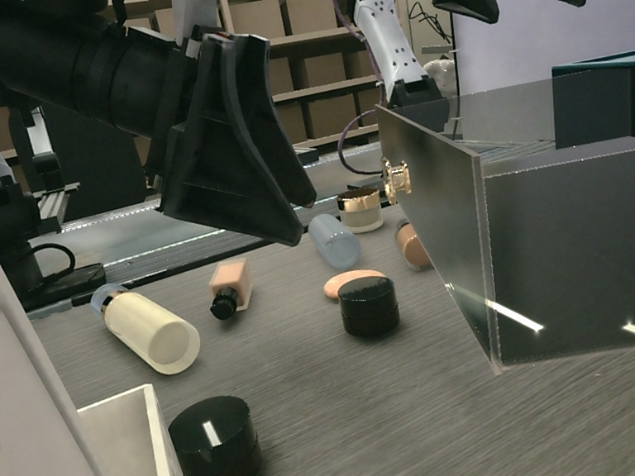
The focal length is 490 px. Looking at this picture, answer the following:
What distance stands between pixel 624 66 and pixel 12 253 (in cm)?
63.1

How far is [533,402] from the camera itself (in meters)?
0.28

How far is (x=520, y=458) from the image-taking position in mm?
242

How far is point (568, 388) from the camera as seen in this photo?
28.2 centimetres

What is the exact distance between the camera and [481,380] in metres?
0.30

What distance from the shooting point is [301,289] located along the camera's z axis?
495 millimetres

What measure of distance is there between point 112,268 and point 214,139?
18.87 inches

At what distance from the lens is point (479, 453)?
250 millimetres

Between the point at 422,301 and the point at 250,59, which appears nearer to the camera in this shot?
the point at 250,59

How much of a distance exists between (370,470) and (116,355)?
0.893ft

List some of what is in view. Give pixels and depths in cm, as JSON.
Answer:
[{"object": "peach foundation bottle", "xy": [230, 269], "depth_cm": 49.4}, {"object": "cream pump bottle", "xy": [179, 341], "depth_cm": 38.0}, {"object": "glass jar", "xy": [360, 217], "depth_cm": 62.4}, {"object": "translucent bottle", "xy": [341, 244], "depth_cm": 51.7}]

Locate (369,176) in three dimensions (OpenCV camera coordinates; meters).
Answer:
(0.101, -0.120, 0.964)

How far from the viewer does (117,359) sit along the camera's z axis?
42.6cm

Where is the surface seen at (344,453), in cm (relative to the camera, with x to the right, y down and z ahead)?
(1.5, 11.7, 26.8)

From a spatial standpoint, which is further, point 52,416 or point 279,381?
point 279,381

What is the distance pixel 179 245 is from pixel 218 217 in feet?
1.53

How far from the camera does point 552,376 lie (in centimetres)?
29.5

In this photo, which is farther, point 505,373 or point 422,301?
point 422,301
